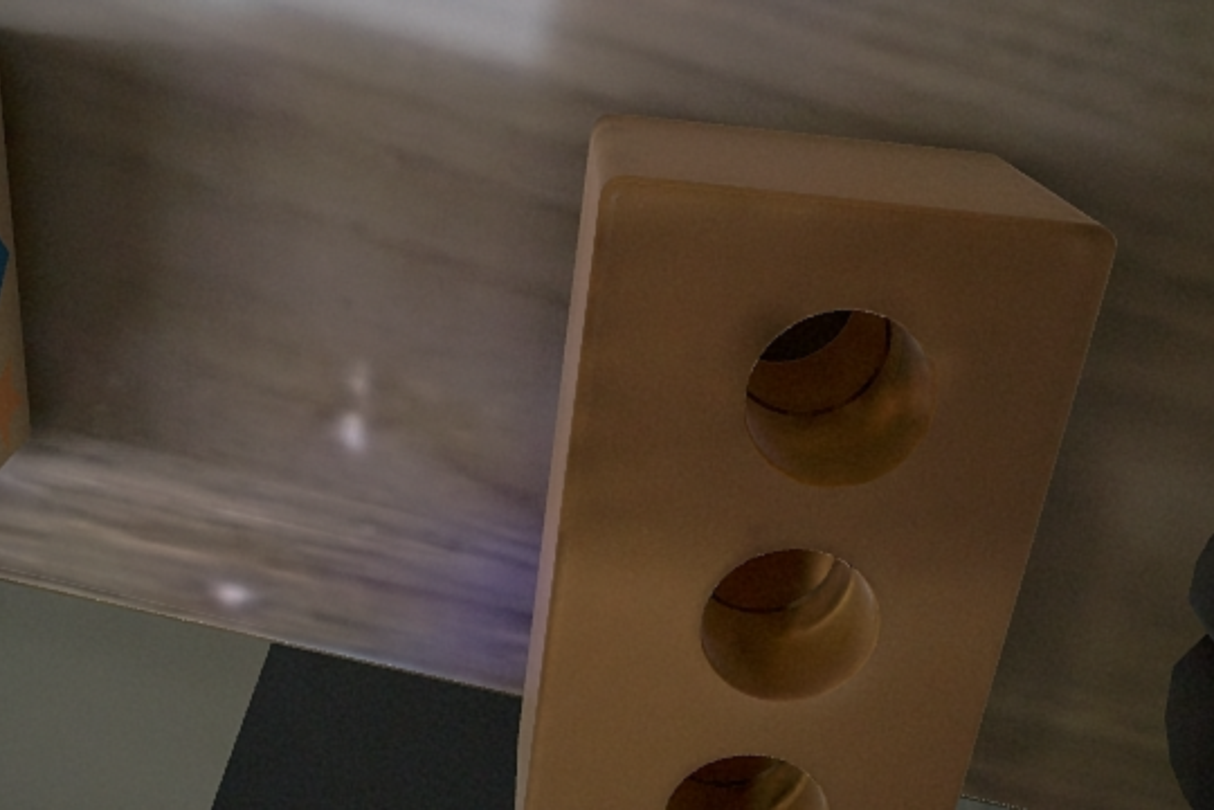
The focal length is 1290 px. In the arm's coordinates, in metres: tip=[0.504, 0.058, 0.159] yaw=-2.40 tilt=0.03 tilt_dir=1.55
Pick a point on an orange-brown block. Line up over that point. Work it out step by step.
Orange-brown block: pixel (778, 565)
Where the gripper would land: (539, 209)
Error right in the picture ≈ 0.033 m
Error up in the picture ≈ -0.048 m
Picture right, in the arm's axes = (cos(yaw), sin(yaw)) = (cos(-2.40), sin(-2.40)) = (-0.737, -0.675)
Picture up, in the arm's axes = (-sin(yaw), cos(yaw)) = (0.675, -0.737)
Move = error right × picture right + error up × picture up = 0.033 × (-0.737, -0.675) + (-0.048) × (0.675, -0.737) = (-0.057, 0.013) m
Goal = tip + move = (0.504, 0.058) + (-0.057, 0.013) = (0.447, 0.071) m
Distance to move = √((-0.057)² + 0.013²) = 0.058 m
Lined up already (within 0.02 m)? 0.058 ≥ 0.02, so no
